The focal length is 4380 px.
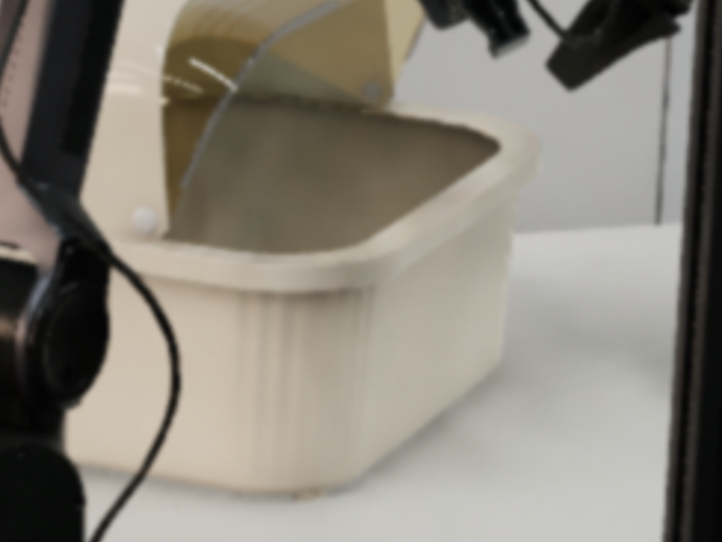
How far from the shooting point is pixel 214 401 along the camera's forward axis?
2323mm

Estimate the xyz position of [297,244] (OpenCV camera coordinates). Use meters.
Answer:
(-0.038, -0.016, 2.635)

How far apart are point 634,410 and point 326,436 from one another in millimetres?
245

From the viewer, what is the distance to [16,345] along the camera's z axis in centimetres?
185.4

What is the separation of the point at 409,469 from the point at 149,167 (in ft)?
0.761

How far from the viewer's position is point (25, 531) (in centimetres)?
187.2

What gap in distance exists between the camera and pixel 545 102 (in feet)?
9.242

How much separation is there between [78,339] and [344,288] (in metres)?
0.441

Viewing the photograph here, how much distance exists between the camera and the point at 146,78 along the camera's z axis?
2.296m

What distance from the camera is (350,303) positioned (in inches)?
91.05

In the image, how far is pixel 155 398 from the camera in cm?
233.7

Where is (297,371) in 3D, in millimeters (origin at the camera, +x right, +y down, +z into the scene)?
(-34, 53, 2310)

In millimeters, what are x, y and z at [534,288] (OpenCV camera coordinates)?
(108, 11, 2720)

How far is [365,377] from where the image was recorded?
7.688 ft

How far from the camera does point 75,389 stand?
6.177 feet
